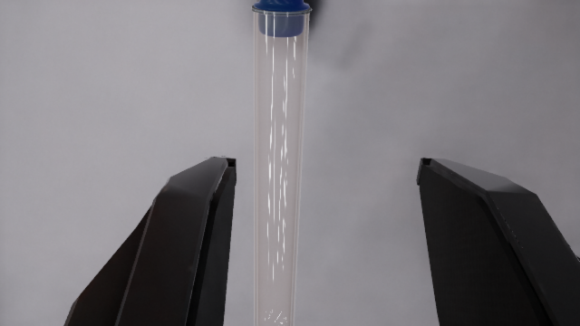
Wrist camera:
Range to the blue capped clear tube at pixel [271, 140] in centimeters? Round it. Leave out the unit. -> 14
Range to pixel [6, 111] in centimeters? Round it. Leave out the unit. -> 16
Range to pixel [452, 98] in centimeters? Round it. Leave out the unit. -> 14
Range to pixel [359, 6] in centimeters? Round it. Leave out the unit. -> 14
